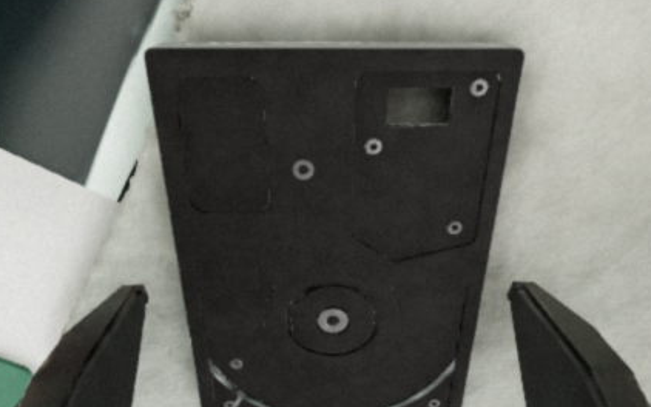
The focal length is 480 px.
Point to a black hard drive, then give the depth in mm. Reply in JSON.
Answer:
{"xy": [330, 329], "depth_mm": 115}

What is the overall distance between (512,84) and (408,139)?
0.85 inches

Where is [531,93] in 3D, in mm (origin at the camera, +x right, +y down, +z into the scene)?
(42, -22, 98)

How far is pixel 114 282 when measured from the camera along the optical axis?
12.0 cm

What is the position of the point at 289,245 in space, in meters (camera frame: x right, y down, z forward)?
(-0.008, 0.009, 0.105)

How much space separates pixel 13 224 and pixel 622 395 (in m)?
0.138

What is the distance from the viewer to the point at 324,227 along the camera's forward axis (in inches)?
4.05

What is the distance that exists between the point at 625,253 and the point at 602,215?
0.54 inches

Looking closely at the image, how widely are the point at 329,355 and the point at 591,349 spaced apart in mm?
59

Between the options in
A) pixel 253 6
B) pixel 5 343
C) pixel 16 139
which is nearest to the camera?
pixel 253 6

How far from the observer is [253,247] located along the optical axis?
4.13 inches

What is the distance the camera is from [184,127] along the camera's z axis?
94mm

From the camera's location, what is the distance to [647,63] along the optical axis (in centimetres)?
9.4

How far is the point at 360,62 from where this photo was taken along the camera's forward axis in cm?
8.8

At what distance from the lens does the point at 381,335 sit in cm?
11.6

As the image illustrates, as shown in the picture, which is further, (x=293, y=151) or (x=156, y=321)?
(x=156, y=321)

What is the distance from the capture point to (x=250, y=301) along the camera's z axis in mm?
112
